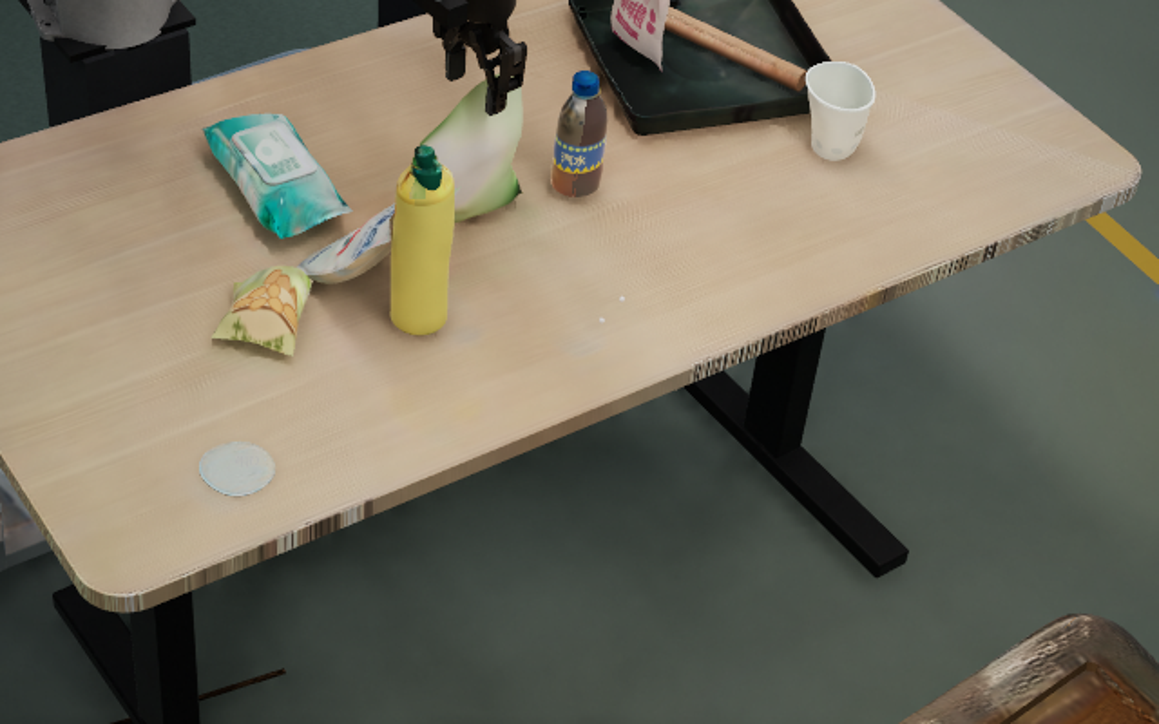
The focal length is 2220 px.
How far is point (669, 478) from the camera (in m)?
3.269
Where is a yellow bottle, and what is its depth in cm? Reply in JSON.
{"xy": [431, 238], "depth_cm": 230.2}
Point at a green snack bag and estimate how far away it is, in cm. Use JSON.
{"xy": [263, 317], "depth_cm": 234.8}
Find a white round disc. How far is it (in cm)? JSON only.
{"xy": [256, 466], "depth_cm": 223.5}
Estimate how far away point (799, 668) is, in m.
3.029
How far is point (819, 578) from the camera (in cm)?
315.1
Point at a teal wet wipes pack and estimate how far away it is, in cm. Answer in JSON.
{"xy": [272, 149], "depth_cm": 252.0}
